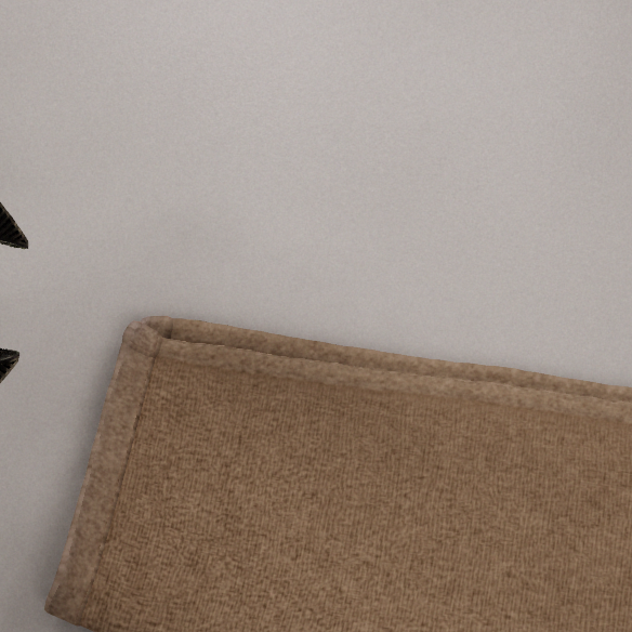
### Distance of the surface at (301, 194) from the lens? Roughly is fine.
0.71 m.

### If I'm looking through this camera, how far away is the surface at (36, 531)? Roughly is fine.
0.65 m.

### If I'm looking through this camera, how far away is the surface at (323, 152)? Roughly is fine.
0.72 m.

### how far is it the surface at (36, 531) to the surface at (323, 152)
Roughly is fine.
0.25 m.

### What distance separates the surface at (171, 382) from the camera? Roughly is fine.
0.66 m.

